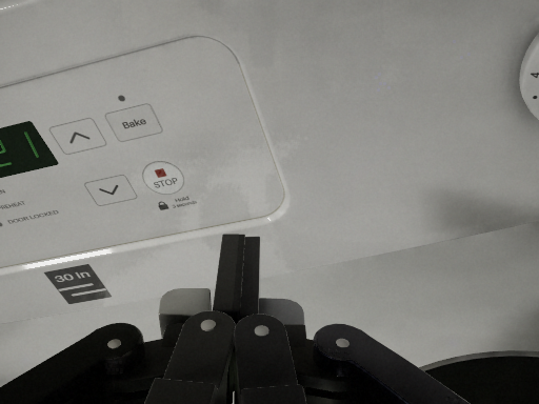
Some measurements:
Operator: Is the separation between the spot at pixel (426, 159) and the tool tip below 200 mm? Write 1 for yes and 0 for no.
Robot: 1
Operator: Estimate the gripper-frame move that brings the fingertips to the spot at pixel (158, 14). (in mm)
Robot: 29 to the left, 61 up, 57 forward
Operator: Please give the horizontal and the vertical move that line up the jaws with the spot at pixel (425, 5). (in mm)
Robot: 60 to the right, 65 up
Operator: Along the approach vector, what's the offset from the TCP to the spot at pixel (425, 5) in mm? Digits only.
Robot: 53
